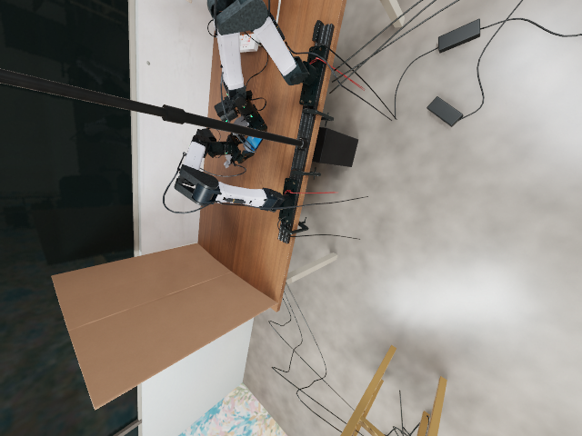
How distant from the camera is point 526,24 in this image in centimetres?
102.3

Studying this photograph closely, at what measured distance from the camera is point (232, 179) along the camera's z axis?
130.6cm

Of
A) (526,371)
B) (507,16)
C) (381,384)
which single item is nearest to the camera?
(507,16)

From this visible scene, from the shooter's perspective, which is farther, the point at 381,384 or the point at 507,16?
the point at 381,384

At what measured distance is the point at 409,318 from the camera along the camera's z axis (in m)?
1.482

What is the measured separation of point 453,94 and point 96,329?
1.957m

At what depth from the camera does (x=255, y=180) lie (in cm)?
118.6

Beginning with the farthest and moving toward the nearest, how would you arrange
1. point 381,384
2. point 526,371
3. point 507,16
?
point 381,384, point 526,371, point 507,16

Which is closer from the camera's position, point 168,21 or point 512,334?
point 168,21

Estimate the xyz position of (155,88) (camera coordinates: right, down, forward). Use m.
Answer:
(-0.679, -0.647, 1.147)

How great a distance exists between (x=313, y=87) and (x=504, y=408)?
1.878 metres

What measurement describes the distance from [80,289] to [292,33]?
146.3 centimetres

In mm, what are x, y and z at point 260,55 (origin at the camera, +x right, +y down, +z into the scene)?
(-142, -755, 1068)

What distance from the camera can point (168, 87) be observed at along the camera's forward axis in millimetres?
1189

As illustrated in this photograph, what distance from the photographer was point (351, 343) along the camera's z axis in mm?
1777

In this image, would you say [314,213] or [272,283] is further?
[314,213]

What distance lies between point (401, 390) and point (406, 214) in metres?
1.207

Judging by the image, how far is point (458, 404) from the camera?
1.360 m

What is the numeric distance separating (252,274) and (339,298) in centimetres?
84.6

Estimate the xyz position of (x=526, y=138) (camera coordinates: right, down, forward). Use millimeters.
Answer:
(1089, -369, 1064)

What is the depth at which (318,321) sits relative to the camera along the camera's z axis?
1.955 metres

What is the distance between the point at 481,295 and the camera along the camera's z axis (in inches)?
48.58

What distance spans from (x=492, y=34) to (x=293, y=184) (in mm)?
1207
